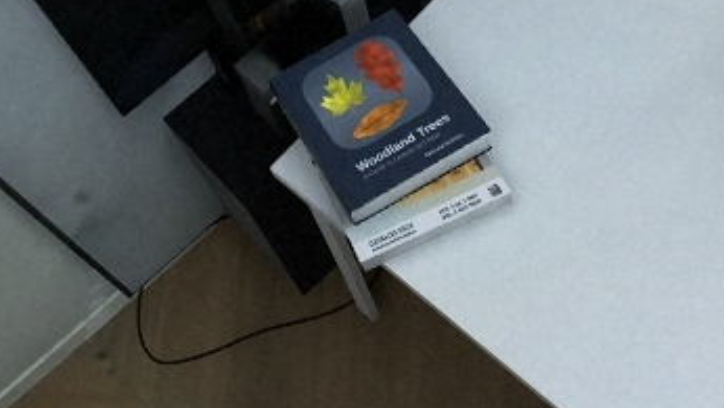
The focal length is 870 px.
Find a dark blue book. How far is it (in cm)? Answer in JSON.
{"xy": [344, 118], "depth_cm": 115.8}
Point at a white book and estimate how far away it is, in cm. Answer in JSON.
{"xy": [455, 210], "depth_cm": 110.0}
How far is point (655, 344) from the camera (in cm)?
99.3
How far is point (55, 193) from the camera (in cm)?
156.6
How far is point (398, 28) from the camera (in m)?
1.21
